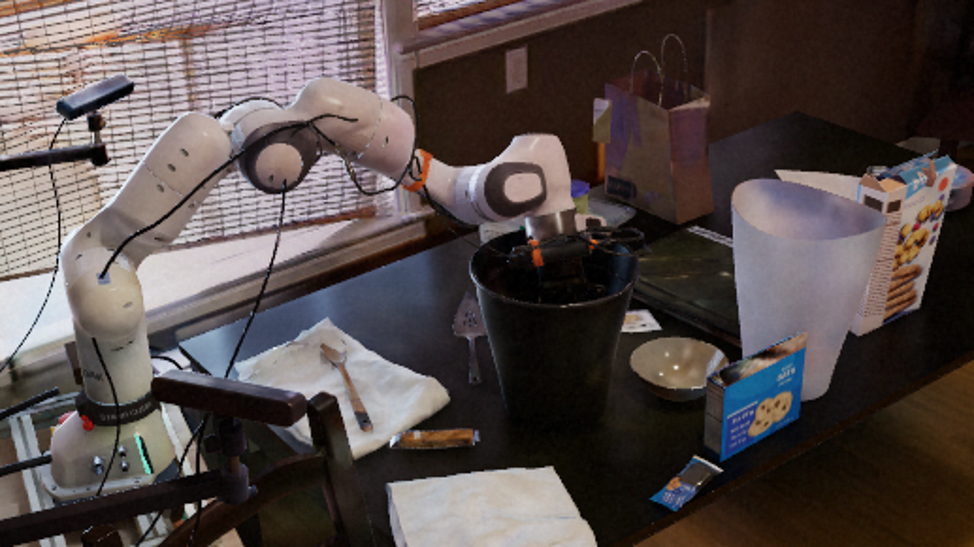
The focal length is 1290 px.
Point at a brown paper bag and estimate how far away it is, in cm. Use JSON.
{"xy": [673, 163], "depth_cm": 271.0}
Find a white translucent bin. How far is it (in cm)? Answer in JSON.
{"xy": [786, 244], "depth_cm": 204.7}
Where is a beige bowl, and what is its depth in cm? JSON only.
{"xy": [686, 366], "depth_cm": 228.6}
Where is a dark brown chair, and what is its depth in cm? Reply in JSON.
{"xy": [300, 476], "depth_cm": 178.2}
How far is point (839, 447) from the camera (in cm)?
331.8
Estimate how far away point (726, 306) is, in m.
2.443
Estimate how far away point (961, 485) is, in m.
3.159
